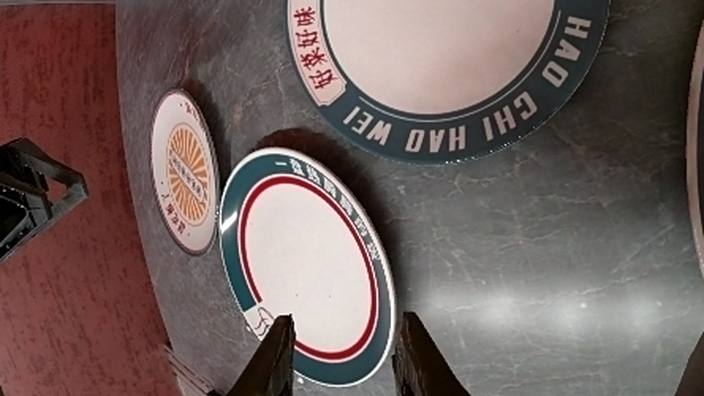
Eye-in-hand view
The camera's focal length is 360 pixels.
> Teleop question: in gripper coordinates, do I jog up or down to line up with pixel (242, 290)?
down
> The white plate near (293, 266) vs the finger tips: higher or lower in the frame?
higher
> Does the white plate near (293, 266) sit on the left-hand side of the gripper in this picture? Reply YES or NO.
YES
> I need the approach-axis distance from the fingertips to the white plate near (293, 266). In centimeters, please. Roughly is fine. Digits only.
13
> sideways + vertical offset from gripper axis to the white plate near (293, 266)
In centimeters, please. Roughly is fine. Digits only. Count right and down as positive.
-4, 10
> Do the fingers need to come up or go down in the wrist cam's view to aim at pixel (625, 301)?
down
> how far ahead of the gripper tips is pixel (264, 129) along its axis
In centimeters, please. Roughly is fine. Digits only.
18
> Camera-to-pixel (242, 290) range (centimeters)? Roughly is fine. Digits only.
30
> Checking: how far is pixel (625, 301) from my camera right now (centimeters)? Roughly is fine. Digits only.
12
